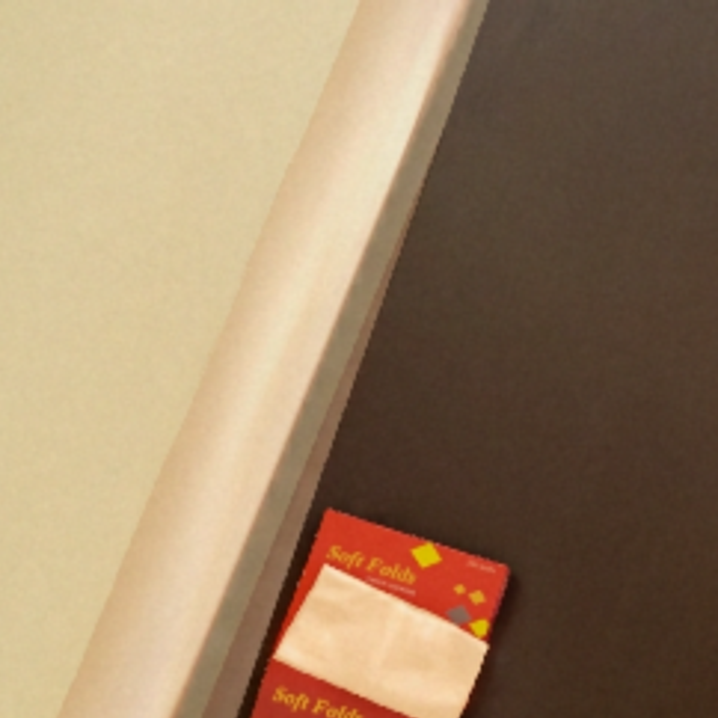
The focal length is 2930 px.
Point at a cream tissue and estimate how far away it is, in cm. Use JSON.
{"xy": [396, 642], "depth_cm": 203.2}
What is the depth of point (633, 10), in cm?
213.3
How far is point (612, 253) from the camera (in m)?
2.109
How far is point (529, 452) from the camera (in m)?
2.084
